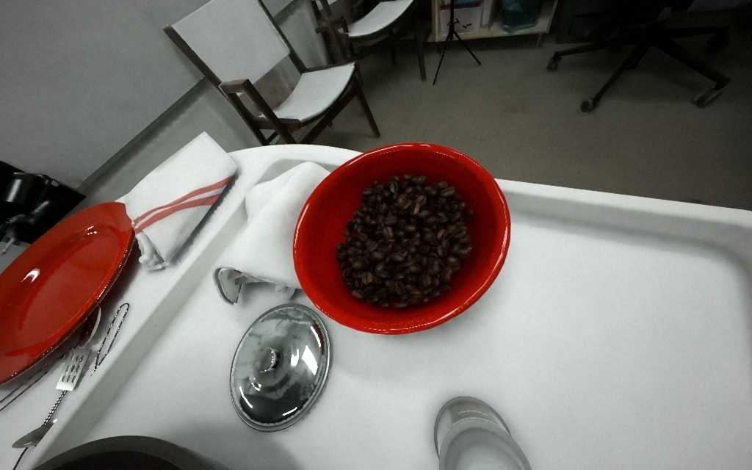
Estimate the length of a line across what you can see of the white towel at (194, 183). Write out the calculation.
True size ≈ 16.2 cm
Endpoints: (138, 243), (225, 151)
Size in pixels = √((225 − 138)² + (243 − 151)²) = 127 px
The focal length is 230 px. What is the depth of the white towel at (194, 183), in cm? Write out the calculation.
Distance = focal length × true size / size in pixels = 230 × 16.2 / 127 = 29.3 cm
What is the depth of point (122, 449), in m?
0.136
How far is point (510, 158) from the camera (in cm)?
112.5
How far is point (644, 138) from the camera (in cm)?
99.7
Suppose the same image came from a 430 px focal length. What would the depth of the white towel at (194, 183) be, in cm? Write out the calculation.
Distance = focal length × true size / size in pixels = 430 × 16.2 / 127 = 54.9 cm
